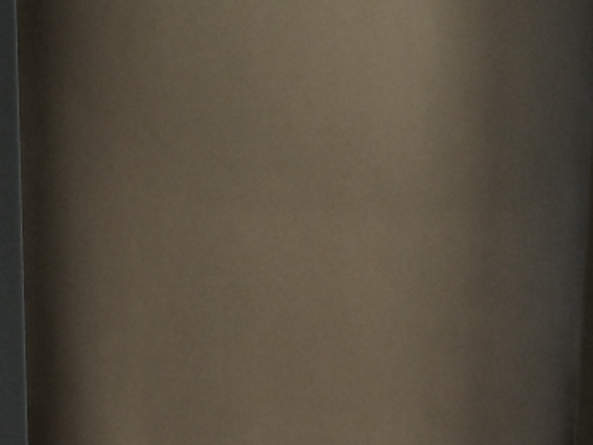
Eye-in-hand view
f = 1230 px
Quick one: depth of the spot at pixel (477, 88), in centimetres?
Somewhere near 9.1 cm.
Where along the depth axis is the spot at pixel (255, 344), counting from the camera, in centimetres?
The spot at pixel (255, 344) sits about 9.2 cm away.
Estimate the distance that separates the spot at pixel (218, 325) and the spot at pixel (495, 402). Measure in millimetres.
~22 mm
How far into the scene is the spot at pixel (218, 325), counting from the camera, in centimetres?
Somewhere near 9.2 cm.
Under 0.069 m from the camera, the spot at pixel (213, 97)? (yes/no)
No
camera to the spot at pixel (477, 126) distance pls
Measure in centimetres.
9.1 cm.
